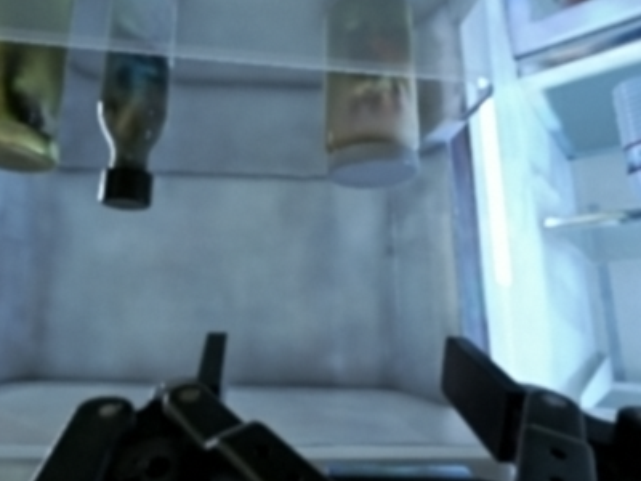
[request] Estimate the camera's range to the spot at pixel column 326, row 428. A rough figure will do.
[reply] About 24 centimetres
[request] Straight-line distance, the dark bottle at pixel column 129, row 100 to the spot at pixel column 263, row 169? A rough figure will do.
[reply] About 18 centimetres
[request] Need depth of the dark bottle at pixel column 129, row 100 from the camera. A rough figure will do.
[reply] About 24 centimetres
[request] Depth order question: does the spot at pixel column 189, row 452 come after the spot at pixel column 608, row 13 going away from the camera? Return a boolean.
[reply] False
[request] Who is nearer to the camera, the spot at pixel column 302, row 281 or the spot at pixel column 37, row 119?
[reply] The spot at pixel column 37, row 119
